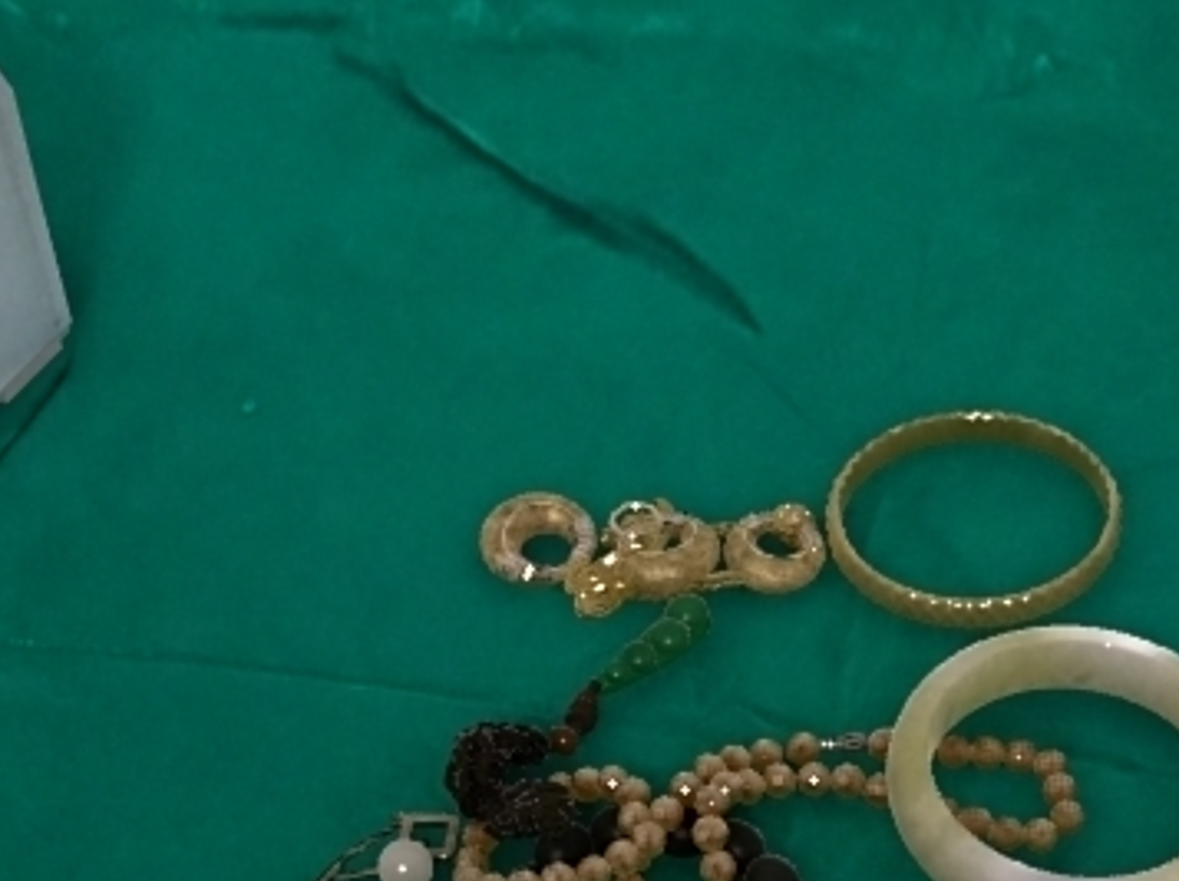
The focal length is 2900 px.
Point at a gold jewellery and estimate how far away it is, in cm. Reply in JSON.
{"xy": [695, 552], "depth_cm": 66.4}
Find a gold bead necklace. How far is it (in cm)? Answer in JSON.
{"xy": [642, 826], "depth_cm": 59.8}
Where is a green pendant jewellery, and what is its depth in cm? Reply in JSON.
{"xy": [553, 803], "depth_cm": 60.0}
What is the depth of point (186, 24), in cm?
83.0
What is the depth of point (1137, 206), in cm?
75.1
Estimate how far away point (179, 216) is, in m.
0.769
